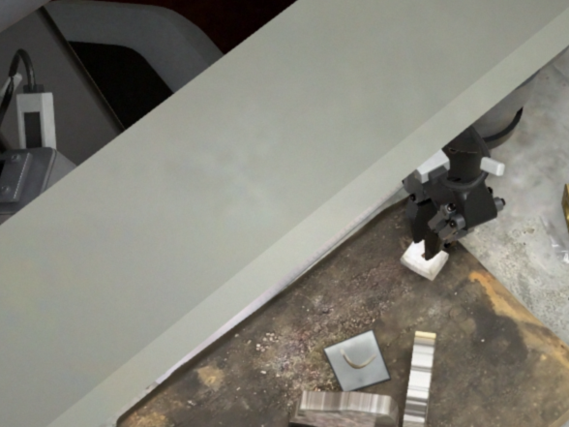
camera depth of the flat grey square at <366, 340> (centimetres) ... 108.4
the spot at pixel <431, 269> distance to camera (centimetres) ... 109.9
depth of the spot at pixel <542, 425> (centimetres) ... 104.5
